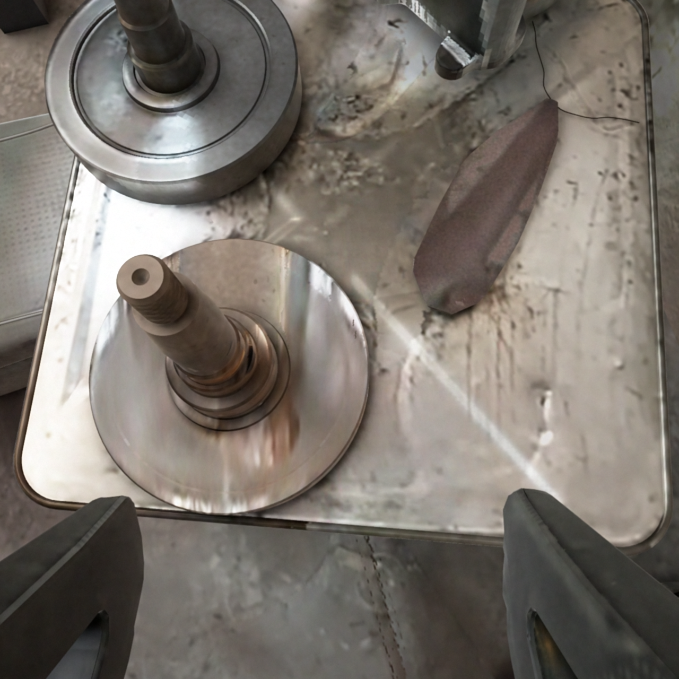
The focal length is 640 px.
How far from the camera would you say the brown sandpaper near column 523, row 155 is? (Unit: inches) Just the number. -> 10.1
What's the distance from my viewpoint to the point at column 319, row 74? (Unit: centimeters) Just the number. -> 27.7
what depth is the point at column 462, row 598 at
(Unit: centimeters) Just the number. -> 46.3
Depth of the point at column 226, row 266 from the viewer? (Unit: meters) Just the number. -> 0.243
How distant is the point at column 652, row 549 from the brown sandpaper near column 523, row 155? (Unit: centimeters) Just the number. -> 34.7
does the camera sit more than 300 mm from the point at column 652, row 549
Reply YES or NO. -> YES
